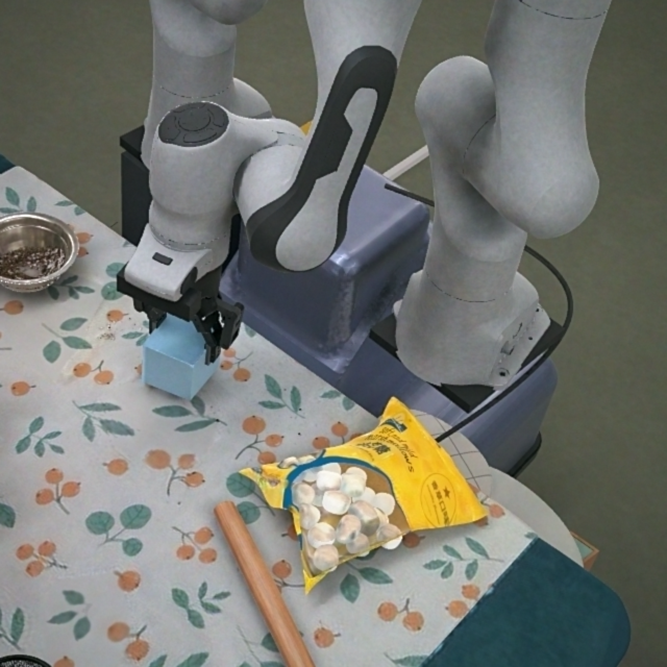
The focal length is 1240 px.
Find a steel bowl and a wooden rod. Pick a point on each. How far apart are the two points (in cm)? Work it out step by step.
Steel bowl: at (17, 228), depth ≈ 163.0 cm
Wooden rod: at (276, 616), depth ≈ 129.3 cm
Difference across the image ≈ 56.2 cm
Depth difference = 163.0 - 129.3 = 33.7 cm
Total distance = √(difference across the image² + depth difference²) = √(56.2² + 33.7²) = 65.5 cm
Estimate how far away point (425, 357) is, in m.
1.549
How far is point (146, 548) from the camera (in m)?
1.359
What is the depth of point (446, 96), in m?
1.357
